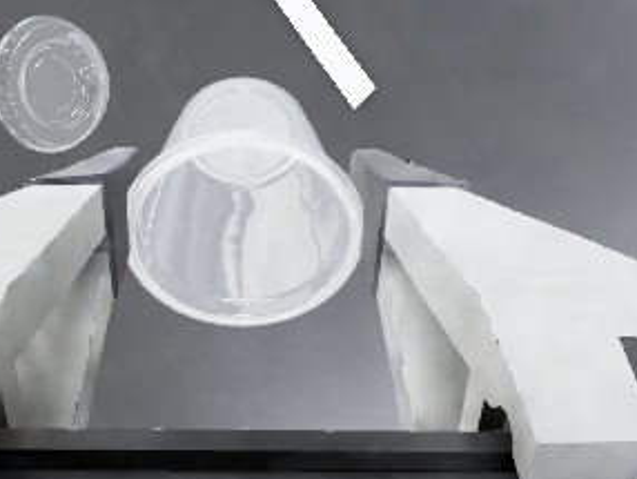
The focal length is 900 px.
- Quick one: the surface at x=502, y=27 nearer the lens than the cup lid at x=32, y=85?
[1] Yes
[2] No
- 1
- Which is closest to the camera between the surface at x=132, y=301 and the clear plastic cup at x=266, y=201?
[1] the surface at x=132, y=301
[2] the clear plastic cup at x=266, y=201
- 2
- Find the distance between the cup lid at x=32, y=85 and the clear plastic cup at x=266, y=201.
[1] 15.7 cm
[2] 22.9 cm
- 1
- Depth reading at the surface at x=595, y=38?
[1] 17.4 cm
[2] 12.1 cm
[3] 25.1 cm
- 3
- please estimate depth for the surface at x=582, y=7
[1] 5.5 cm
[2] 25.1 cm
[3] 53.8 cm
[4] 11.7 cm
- 2
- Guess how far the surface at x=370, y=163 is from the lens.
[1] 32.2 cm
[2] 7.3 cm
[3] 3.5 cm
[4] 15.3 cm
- 4
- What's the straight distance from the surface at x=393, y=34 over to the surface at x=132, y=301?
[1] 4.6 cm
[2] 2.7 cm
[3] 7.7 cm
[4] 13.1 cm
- 4
